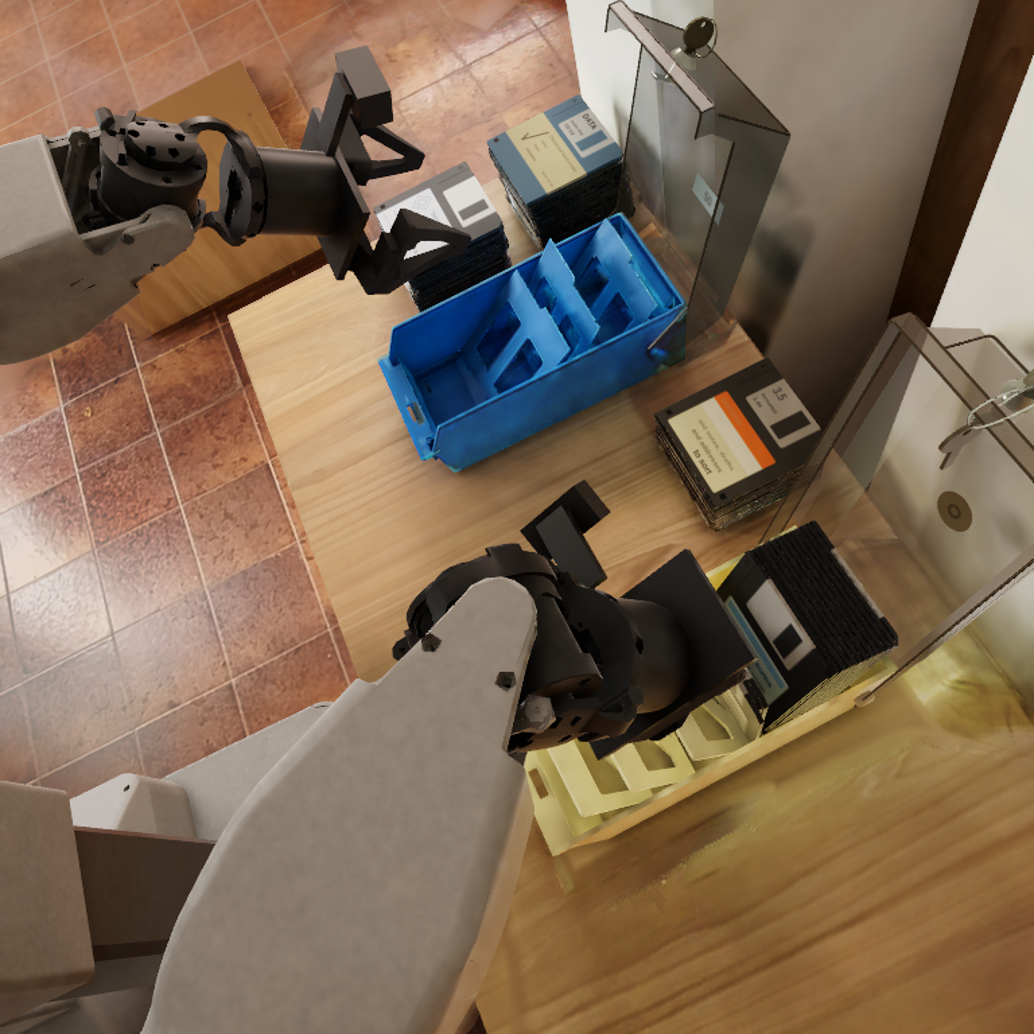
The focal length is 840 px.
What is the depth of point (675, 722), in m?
0.450
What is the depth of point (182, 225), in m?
0.517
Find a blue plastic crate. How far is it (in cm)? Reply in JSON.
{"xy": [461, 366], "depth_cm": 75.2}
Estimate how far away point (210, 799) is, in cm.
126.6
